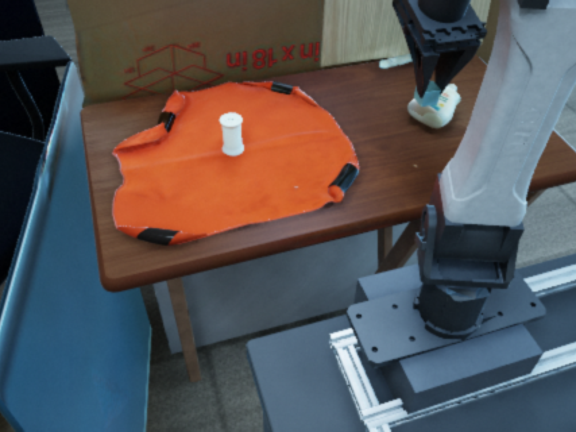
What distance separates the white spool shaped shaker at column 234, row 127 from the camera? Maybe 706 mm.
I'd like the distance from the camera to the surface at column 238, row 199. Depth: 680 mm.
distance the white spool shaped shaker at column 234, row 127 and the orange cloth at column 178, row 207 Around 124 mm.
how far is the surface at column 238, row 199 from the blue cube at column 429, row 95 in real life It comes to 275 mm.
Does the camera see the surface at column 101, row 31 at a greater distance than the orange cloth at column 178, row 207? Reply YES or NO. YES.
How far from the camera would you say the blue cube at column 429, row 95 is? The depth is 704 mm.
